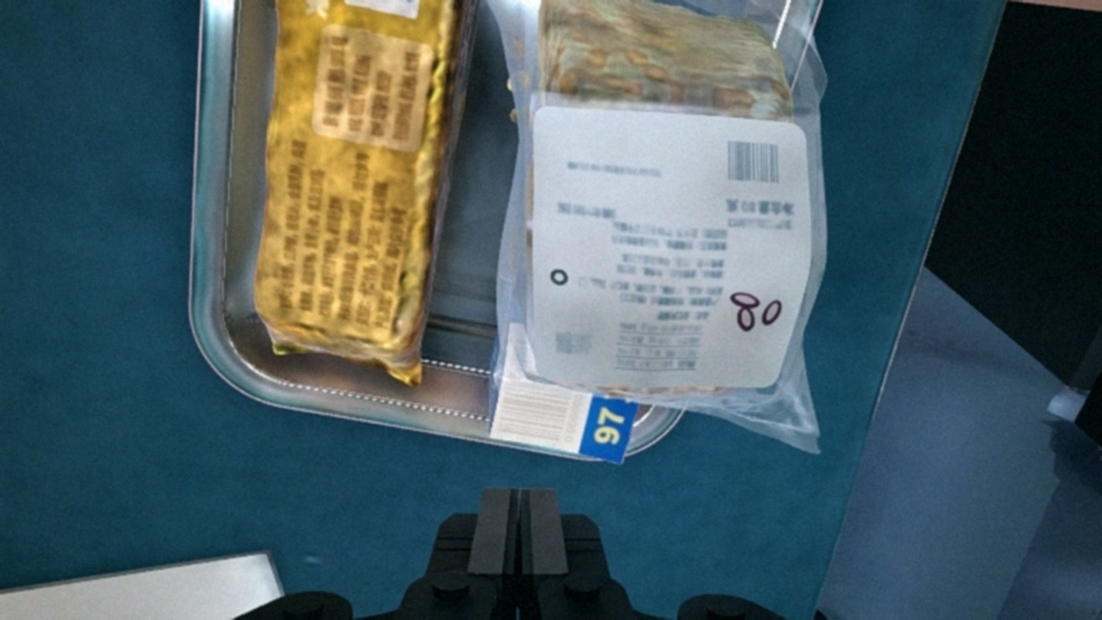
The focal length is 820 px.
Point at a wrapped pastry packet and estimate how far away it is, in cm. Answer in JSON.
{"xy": [721, 137], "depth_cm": 18.0}
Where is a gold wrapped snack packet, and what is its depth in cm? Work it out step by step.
Location: (365, 190)
Endpoints: (265, 167), (448, 194)
Span in the image = sqrt((448 - 265)^2 + (194 - 167)^2) = 185 px
Actual span: about 5.5 cm
Distance = focal length * actual span / span in the image = 820 * 5.5 / 185 = 24.4 cm
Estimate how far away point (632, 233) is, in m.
0.18
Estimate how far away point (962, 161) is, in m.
0.44
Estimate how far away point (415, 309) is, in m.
0.26
